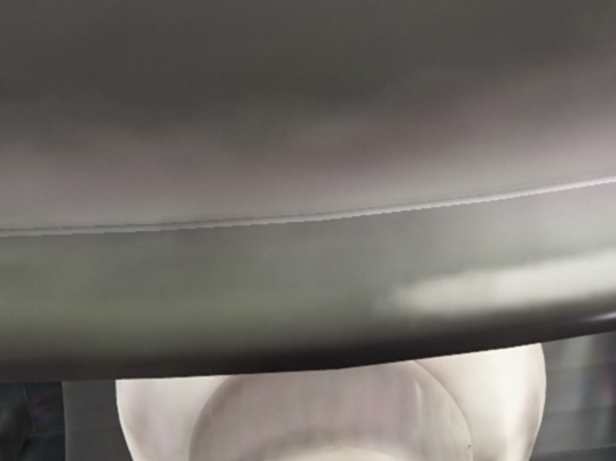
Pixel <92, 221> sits 44mm from the camera.
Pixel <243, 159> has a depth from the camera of 46mm.
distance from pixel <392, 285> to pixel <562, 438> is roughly 186mm
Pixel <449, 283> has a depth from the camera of 43mm.
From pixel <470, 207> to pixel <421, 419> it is 66mm.
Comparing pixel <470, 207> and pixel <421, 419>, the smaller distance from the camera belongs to pixel <470, 207>.
